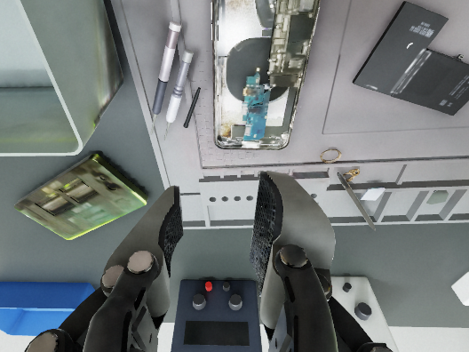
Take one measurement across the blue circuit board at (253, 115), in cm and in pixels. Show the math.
Physical size ≈ 6.0 cm
Endpoints: (250, 140), (259, 72)
Size in the image = √((259 - 250)² + (140 - 72)²) = 69 px
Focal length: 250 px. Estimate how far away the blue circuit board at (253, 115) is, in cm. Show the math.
Depth = focal length × physical size / size in the image = 250 × 6.0 / 69 = 21.7 cm
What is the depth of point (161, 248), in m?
0.09
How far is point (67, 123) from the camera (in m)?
0.17
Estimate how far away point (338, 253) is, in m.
0.36
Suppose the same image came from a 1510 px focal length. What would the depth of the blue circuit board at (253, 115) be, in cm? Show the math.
Depth = focal length × physical size / size in the image = 1510 × 6.0 / 69 = 131.3 cm
